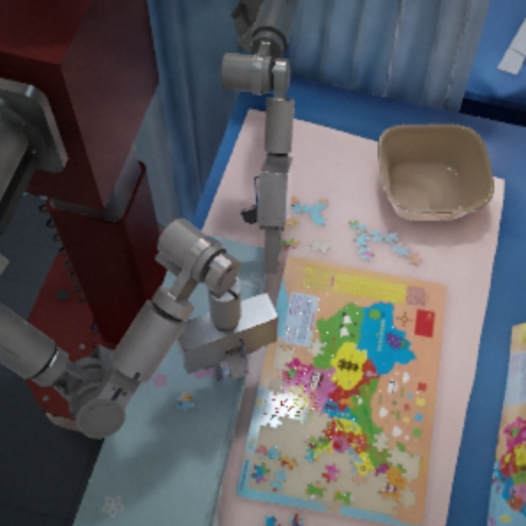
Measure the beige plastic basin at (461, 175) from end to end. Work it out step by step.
True span: about 21.6 cm
Endpoints: (379, 174), (492, 170)
Span in the image = sqrt((492 - 379)^2 + (174 - 170)^2) = 113 px
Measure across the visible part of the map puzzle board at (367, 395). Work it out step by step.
True span: about 29.9 cm
Endpoints: (261, 376), (435, 407)
Span in the image = sqrt((435 - 261)^2 + (407 - 376)^2) = 177 px
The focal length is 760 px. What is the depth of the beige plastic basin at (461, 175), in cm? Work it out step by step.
Distance from the camera = focal length * true span / span in the image = 760 * 21.6 / 113 = 145.3 cm
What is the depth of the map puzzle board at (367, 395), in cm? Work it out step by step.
Distance from the camera = focal length * true span / span in the image = 760 * 29.9 / 177 = 128.4 cm
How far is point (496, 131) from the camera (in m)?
1.584
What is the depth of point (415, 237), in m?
1.447
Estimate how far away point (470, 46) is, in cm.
145.2
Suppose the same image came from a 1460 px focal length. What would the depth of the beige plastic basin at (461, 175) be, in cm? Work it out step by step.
Distance from the camera = focal length * true span / span in the image = 1460 * 21.6 / 113 = 279.1 cm
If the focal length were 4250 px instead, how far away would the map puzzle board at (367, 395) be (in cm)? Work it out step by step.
Distance from the camera = focal length * true span / span in the image = 4250 * 29.9 / 177 = 717.9 cm
